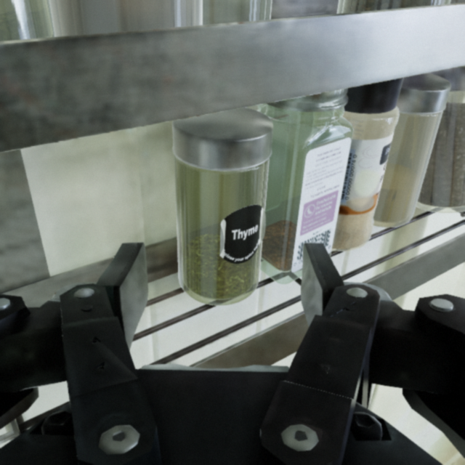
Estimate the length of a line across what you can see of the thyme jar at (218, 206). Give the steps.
Actual size ≈ 4.2 cm
Edges: (175, 206), (265, 206)
Size in the image = 265 − 175 = 90 px
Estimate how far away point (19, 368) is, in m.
0.111
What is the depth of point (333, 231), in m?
0.263
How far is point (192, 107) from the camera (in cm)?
13.8
